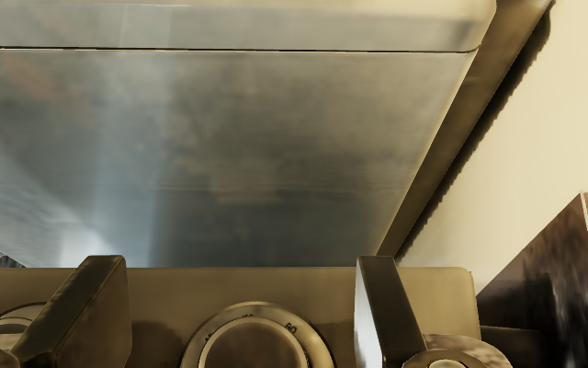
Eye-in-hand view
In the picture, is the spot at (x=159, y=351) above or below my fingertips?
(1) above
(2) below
(2)

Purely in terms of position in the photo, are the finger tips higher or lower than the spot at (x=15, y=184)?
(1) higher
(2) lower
(2)

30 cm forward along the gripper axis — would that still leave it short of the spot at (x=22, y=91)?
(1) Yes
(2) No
(2)

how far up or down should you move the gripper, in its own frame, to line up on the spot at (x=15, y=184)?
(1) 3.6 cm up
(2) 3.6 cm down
(2)

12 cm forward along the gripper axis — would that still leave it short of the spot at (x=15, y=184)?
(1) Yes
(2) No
(1)

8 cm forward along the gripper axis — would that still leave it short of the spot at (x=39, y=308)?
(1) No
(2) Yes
(1)

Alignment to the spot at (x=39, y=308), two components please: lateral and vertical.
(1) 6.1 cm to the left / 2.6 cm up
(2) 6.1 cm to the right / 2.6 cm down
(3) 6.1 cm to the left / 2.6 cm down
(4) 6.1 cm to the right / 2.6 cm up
(3)

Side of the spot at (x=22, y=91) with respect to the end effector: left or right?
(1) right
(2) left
(2)

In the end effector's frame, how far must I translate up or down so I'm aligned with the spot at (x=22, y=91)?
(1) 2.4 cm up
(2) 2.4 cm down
(1)

